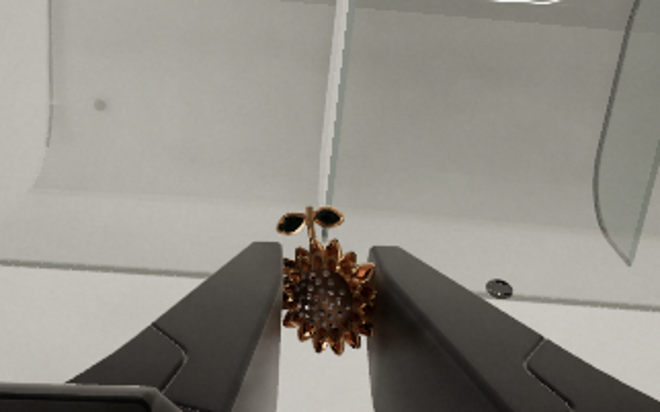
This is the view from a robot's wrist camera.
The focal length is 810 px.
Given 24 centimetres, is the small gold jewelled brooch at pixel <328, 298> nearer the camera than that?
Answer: yep
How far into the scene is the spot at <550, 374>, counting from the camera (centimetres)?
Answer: I'd say 7.1 centimetres.
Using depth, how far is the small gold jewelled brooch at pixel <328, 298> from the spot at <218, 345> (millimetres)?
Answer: It's about 32 millimetres.
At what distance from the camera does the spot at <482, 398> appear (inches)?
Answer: Around 2.7 inches.
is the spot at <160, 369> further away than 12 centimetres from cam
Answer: nope
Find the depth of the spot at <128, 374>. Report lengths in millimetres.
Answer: The camera is 65 millimetres from the spot at <128, 374>.
